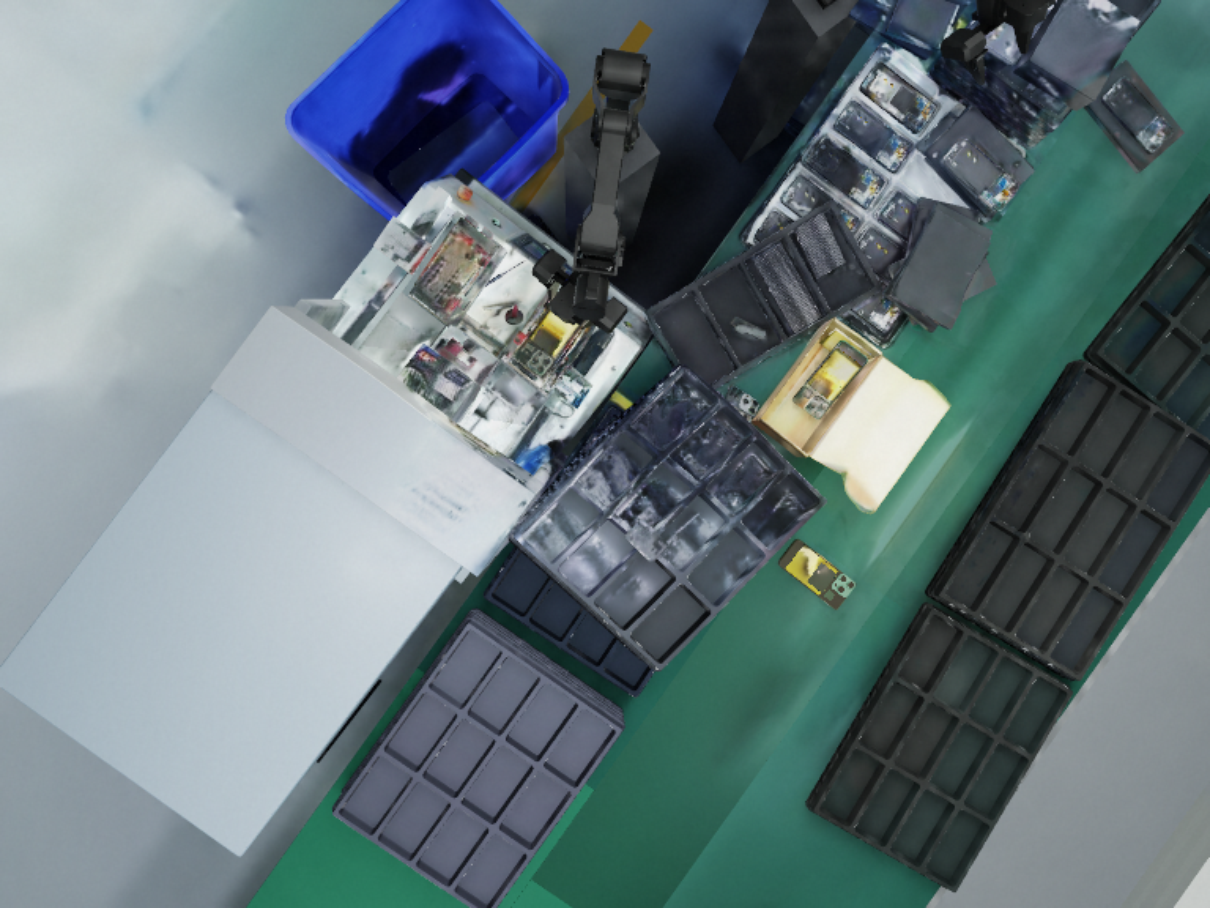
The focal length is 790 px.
depth at the phone housing at (1128,96) = 1.61 metres
the dark grey parts tray at (700,346) actual length = 0.45 metres
the dark grey parts tray at (700,346) camera range = 1.60 metres
the cardboard box at (889,435) span across = 0.30 metres
